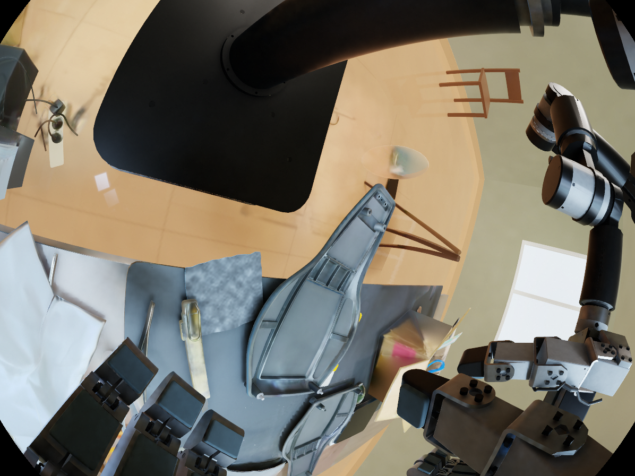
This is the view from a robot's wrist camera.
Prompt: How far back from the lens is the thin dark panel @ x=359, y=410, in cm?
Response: about 46.6 centimeters

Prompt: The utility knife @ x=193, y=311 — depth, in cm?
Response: about 19.4 centimeters

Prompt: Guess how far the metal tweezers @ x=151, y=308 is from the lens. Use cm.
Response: about 16.8 centimeters

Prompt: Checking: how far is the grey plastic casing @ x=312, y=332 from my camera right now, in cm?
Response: about 32.1 centimeters

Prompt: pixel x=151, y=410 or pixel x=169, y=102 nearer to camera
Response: pixel x=151, y=410

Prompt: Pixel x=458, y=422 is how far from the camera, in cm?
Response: about 7.6 centimeters

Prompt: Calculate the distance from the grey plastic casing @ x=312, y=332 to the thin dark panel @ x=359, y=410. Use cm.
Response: about 31.0 centimeters

